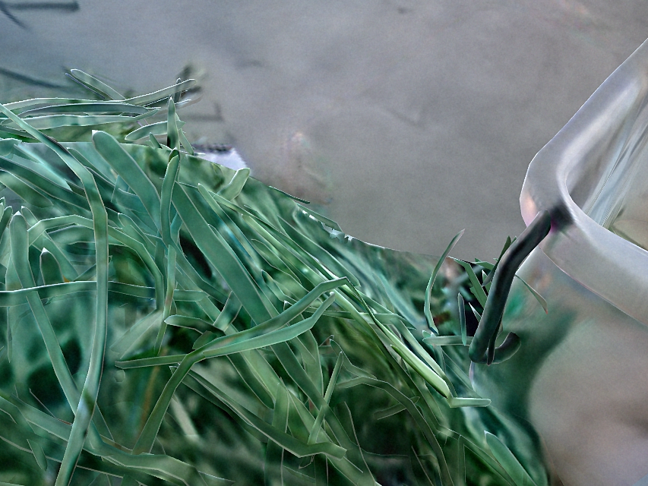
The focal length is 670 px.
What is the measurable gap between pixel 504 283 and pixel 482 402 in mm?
86

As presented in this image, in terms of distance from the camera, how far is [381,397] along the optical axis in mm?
345

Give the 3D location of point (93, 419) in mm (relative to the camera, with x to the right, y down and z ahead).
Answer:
(-93, 71, 275)

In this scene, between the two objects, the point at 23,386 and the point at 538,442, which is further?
the point at 538,442

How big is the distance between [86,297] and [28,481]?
81mm

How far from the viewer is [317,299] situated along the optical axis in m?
0.370

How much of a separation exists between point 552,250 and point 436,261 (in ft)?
0.526

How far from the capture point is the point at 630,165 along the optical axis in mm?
554

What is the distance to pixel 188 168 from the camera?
424 millimetres

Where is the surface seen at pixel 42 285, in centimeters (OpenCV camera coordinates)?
(-12.9, 2.0, 31.3)

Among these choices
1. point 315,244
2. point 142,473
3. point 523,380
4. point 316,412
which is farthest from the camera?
point 315,244

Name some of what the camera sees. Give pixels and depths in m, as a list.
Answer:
- green leaves (74, 441): 0.256 m

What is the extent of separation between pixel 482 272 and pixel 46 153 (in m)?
0.275

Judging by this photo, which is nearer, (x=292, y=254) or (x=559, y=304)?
(x=559, y=304)

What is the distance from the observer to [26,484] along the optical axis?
25.9 centimetres

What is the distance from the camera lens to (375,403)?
34.1 centimetres

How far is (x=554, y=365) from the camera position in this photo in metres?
0.340

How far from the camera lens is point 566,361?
332 millimetres
